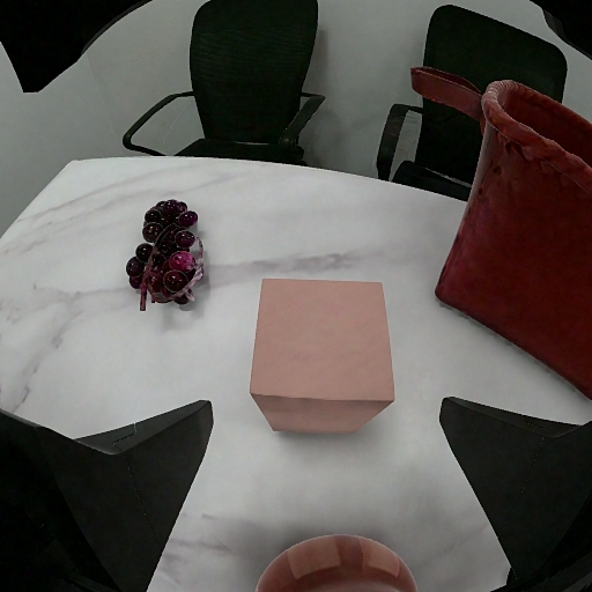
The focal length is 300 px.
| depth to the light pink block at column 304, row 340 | 5.0 inches |
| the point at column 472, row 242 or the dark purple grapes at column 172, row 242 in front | the point at column 472, row 242 |
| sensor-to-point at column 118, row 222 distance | 13.2 inches |
